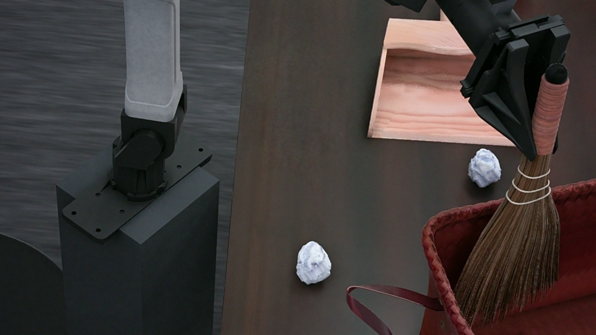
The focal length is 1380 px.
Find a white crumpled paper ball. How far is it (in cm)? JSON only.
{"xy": [488, 168], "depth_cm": 167.2}
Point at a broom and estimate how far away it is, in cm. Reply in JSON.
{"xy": [486, 281], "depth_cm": 142.7}
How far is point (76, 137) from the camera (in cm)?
271.4
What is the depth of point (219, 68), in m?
2.885
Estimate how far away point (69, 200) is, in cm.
165.8
